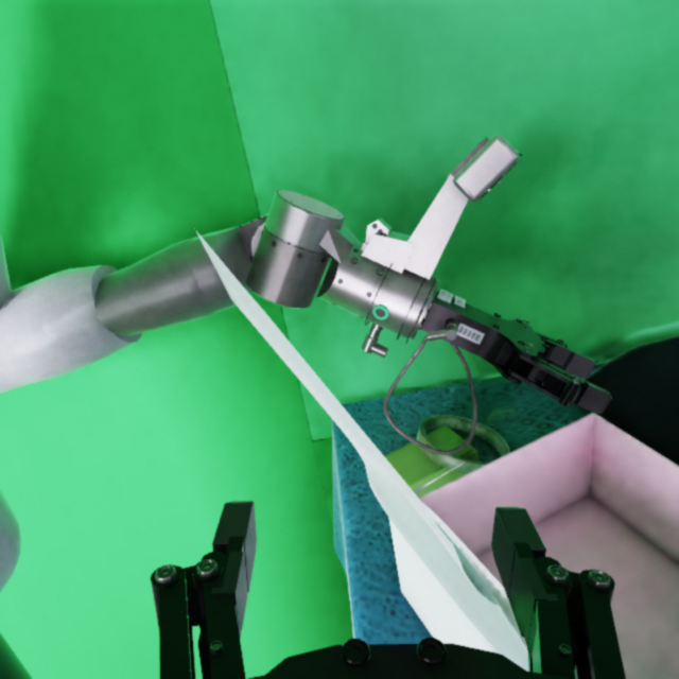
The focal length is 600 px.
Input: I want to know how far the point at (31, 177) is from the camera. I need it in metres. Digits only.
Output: 0.558
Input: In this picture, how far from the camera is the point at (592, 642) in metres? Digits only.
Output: 0.130
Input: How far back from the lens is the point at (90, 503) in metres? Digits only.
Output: 0.752
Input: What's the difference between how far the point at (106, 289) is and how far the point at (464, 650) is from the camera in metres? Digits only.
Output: 0.381
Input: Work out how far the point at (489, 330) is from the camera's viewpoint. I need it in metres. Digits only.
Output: 0.469
